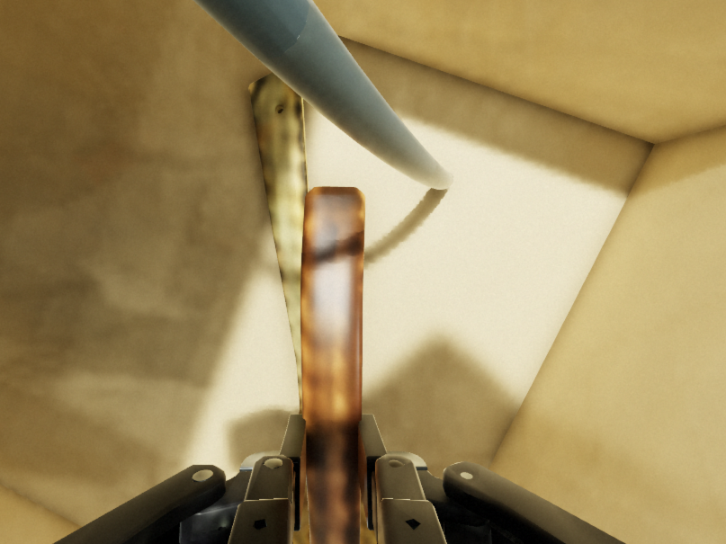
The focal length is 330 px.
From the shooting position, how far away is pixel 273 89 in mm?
159

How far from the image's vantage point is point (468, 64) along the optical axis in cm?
15.3

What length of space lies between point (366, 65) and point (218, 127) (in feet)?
0.287

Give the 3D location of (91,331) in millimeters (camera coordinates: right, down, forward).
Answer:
(-173, 37, 188)

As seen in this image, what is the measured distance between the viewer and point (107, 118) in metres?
0.167

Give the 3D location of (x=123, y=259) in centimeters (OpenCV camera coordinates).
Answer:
(-14.7, -0.9, 18.0)

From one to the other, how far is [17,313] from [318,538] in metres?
0.225

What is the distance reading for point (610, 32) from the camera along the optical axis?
0.112 m

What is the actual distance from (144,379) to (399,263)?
17.2cm

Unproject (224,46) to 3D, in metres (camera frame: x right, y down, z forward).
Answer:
(-0.077, -0.125, 0.162)

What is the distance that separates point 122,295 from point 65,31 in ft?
0.518

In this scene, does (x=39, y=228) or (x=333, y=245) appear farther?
(x=39, y=228)

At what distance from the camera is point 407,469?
0.097 m

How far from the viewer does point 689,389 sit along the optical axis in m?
0.121

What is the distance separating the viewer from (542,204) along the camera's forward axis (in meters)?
0.177

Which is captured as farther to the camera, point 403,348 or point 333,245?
point 403,348

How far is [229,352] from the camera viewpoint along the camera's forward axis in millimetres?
190

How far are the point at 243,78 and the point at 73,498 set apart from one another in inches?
11.49

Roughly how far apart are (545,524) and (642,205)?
150mm

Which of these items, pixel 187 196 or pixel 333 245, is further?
pixel 187 196

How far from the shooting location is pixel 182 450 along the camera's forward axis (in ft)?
0.656
